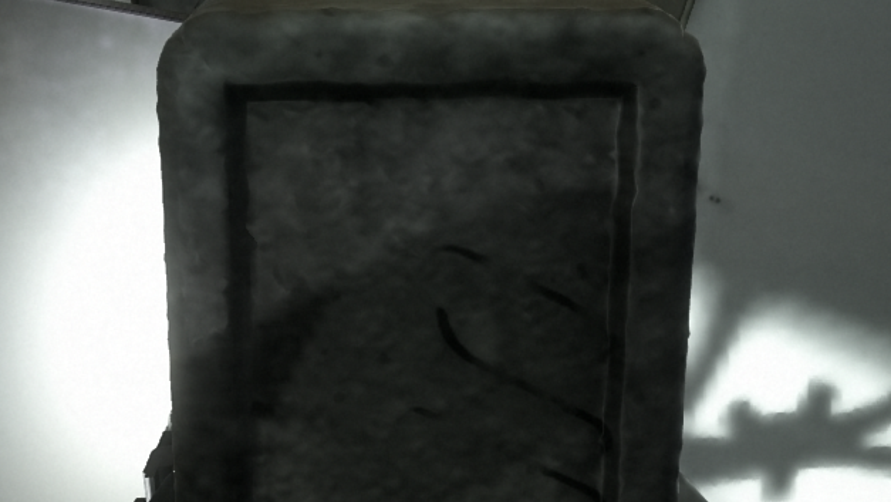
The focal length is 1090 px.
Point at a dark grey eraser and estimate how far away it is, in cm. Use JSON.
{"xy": [512, 388], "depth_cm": 10.7}
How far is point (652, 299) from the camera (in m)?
0.104
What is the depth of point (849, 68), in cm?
21.0
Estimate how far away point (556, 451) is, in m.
0.108
